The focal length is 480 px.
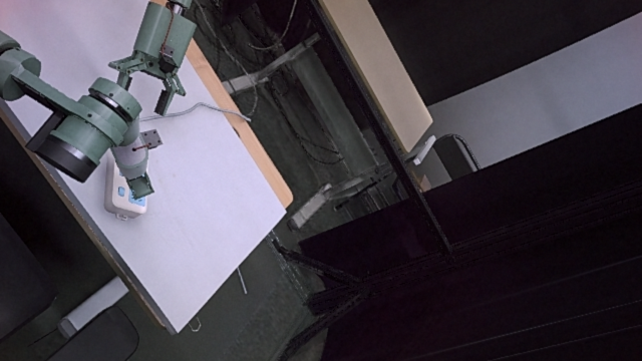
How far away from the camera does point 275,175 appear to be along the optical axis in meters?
1.358

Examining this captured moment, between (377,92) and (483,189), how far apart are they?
1.913 feet

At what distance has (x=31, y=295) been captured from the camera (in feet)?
2.940

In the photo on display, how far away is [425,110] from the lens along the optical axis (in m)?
2.502

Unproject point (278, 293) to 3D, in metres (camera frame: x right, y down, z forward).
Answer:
(-0.188, 0.498, 2.123)

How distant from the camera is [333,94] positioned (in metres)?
2.516

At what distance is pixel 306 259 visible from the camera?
218.2 centimetres

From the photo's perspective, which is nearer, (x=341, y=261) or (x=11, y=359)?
(x=11, y=359)

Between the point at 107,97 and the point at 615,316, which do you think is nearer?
the point at 107,97

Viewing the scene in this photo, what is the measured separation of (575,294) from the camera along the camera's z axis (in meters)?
1.588

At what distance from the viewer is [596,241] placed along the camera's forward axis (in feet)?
5.690

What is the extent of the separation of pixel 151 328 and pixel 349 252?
0.990 m

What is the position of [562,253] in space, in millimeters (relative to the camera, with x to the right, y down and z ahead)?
(899, 271, 1790)

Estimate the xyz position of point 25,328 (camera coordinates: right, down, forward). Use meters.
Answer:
(-0.780, 0.391, 1.270)

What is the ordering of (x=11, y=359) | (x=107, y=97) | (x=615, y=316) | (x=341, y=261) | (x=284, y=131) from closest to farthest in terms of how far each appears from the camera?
(x=107, y=97), (x=11, y=359), (x=615, y=316), (x=341, y=261), (x=284, y=131)

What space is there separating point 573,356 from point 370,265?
1143 millimetres

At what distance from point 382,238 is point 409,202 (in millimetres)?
219

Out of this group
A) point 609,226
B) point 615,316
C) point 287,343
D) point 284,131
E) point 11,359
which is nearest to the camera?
point 11,359

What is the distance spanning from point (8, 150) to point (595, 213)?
187.2cm

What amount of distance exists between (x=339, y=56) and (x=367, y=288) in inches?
38.38

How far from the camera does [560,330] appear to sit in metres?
1.418

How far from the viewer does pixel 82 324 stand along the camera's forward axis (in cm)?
135.3
